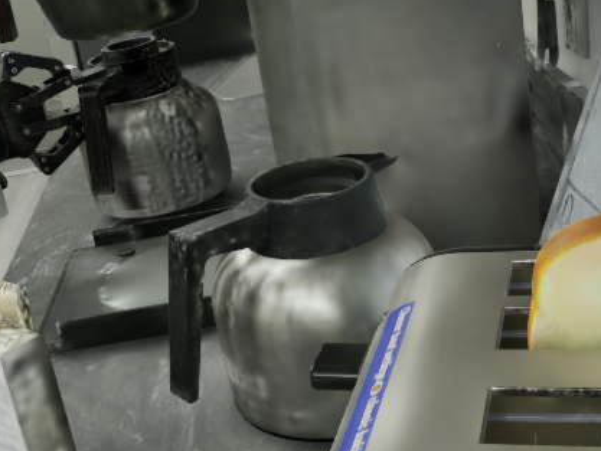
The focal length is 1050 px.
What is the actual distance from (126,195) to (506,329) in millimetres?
729

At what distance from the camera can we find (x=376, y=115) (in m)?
0.832

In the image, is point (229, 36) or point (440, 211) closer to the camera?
point (440, 211)

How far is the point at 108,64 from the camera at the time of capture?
1.138 meters

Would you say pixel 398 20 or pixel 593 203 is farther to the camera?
pixel 398 20

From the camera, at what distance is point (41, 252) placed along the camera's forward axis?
1132mm

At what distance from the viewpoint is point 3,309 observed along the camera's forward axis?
579 mm

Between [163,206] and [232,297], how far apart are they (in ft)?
1.462

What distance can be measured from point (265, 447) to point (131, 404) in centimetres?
13.4

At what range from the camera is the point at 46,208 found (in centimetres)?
127.0

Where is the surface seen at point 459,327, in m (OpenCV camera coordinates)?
(0.067, 0.043, 0.446)

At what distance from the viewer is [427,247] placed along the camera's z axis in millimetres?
735

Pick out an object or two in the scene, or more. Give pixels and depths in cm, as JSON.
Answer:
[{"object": "silver coffee pot", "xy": [152, 150], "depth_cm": 111.3}, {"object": "tall rectangular box", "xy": [3, 435], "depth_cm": 57.4}]

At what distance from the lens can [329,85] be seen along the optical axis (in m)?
0.822

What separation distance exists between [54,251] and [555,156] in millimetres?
547

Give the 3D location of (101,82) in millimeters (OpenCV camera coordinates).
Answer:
(-204, -146, 1073)

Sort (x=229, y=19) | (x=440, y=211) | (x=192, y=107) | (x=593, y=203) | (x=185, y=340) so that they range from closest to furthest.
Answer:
(x=185, y=340) → (x=593, y=203) → (x=440, y=211) → (x=192, y=107) → (x=229, y=19)

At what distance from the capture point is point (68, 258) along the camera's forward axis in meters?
1.072
